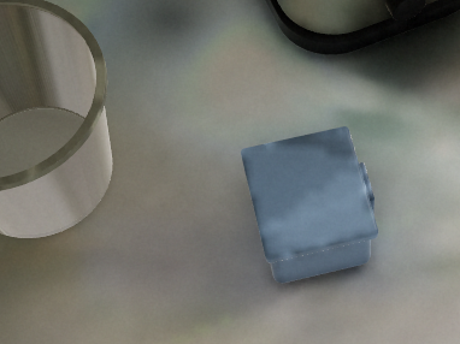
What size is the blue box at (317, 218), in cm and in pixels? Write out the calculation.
Real size ~ 8.8 cm
Edges: (297, 135), (330, 271)
Apparent size = sqrt((330 - 297)**2 + (271 - 135)**2) = 140 px
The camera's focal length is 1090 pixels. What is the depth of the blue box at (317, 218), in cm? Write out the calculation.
Distance from the camera = focal length * real size / apparent size = 1090 * 8.8 / 140 = 68.5 cm
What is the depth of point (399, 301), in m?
0.697
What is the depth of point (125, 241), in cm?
71.3
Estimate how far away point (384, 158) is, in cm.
74.3
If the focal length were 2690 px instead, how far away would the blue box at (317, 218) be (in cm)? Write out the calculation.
Distance from the camera = focal length * real size / apparent size = 2690 * 8.8 / 140 = 169.1 cm
